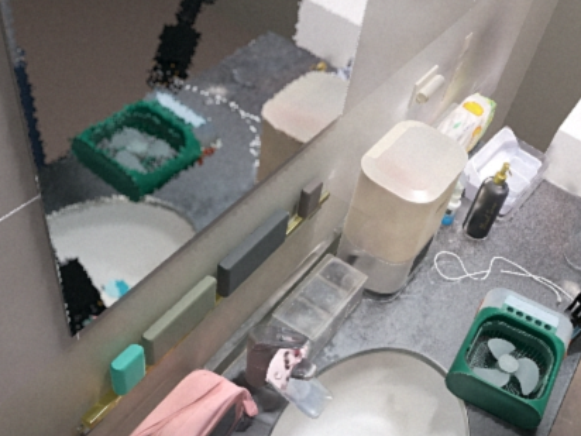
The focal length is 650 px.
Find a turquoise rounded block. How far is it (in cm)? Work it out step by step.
Pixel: (123, 377)
Opposite edges: (112, 384), (143, 353)
Span in pixels = √((143 - 112)² + (384 - 353)²) = 44 px
Physical span ≈ 5.7 cm
Distance from the camera = focal length · physical span / span in pixels = 650 · 5.7 / 44 = 84.2 cm
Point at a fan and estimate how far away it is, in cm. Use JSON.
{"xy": [528, 376], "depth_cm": 134.0}
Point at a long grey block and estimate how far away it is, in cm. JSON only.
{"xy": [175, 323], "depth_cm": 92.0}
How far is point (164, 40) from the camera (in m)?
0.607
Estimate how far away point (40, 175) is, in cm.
55.6
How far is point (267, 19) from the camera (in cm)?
74.6
